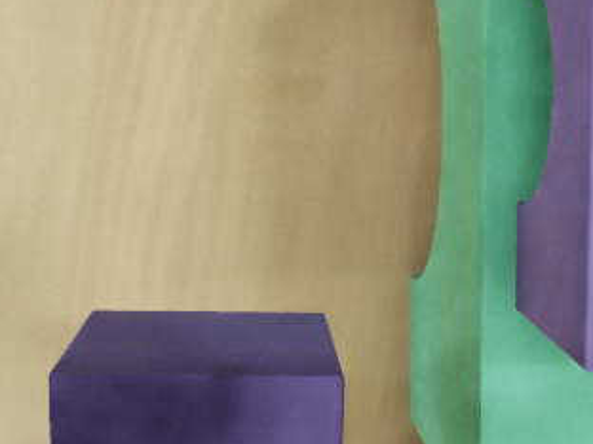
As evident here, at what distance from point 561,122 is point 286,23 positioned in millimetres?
106

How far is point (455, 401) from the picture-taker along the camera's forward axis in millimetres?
213

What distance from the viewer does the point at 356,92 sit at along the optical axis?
10.12 inches

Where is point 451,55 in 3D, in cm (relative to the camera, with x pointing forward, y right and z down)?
(20.9, 2.8, -3.0)

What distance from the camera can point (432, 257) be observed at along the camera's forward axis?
0.23 meters

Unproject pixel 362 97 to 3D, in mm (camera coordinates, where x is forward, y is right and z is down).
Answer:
(257, 15, -28)

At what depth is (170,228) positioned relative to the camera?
259 mm

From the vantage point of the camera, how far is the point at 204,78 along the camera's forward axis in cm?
25.4

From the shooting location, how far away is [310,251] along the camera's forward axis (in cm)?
26.2

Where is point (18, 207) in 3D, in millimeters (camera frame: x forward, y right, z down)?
(256, -65, -3)

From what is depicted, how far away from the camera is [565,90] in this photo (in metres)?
0.16

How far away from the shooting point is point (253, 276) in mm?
262

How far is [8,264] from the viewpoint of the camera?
0.847 ft
